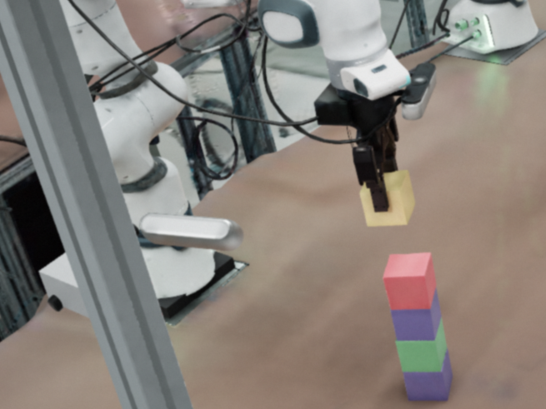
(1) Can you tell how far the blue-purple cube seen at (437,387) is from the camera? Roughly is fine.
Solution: 2.0 m
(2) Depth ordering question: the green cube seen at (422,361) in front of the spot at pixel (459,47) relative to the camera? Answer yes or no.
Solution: yes
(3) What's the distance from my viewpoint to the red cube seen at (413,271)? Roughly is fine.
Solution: 1.9 m
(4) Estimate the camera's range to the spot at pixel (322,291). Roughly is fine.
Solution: 2.3 m
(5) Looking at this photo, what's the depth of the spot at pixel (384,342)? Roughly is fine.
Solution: 2.2 m
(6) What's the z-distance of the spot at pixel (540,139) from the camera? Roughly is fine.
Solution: 2.6 m
